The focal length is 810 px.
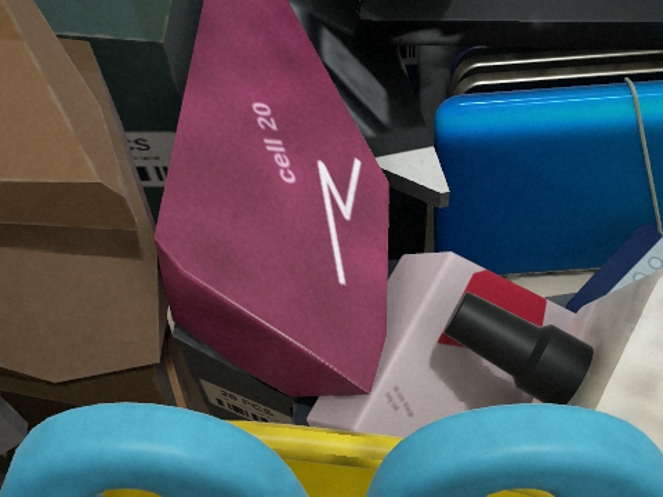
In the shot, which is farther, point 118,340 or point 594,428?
point 118,340

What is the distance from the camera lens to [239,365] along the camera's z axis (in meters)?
0.236

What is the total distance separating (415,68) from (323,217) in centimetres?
13.2

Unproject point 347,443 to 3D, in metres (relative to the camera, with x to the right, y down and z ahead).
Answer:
(0.003, 0.034, 0.142)

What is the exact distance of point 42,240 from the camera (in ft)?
0.731

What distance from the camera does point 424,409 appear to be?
0.728ft

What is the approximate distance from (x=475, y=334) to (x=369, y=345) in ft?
0.107

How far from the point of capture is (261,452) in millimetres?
82

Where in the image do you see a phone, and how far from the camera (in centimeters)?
(488,82), 27.8 centimeters

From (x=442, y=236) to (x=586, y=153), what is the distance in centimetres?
6.0

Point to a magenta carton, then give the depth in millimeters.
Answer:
(300, 297), 221 millimeters

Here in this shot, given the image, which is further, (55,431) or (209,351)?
(209,351)

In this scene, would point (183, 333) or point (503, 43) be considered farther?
point (503, 43)

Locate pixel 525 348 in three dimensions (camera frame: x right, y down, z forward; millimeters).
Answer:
(47, 24, 196)

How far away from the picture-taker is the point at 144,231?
0.228 metres

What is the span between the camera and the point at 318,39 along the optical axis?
0.296 m

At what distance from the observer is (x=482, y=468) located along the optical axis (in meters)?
0.076

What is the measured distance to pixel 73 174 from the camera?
196mm

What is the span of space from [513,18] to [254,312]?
14.0 cm
